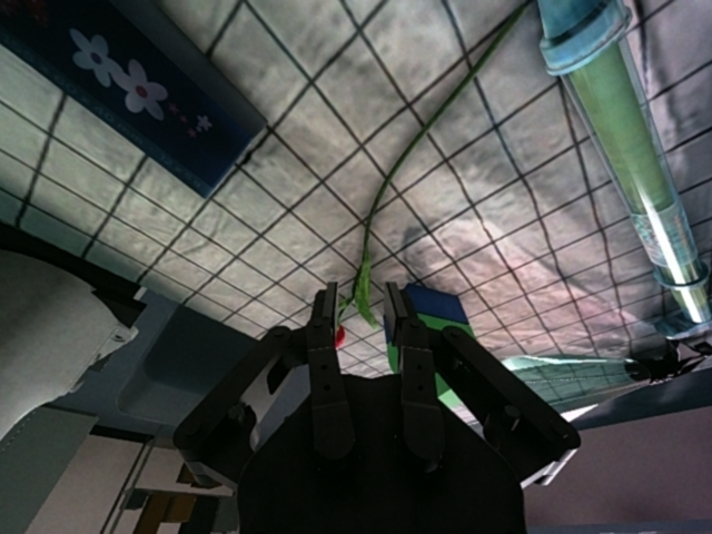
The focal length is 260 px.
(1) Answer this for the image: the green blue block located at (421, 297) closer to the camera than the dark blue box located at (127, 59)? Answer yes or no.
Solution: No
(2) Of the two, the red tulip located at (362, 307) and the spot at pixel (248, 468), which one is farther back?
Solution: The red tulip located at (362, 307)
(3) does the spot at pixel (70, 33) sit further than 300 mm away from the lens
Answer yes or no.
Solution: No
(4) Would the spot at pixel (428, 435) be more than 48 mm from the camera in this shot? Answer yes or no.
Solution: Yes
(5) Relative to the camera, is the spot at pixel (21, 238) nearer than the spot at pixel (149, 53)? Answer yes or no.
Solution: No
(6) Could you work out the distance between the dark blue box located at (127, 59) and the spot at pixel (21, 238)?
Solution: Approximately 250 mm
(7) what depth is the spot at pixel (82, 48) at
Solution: Approximately 110 mm
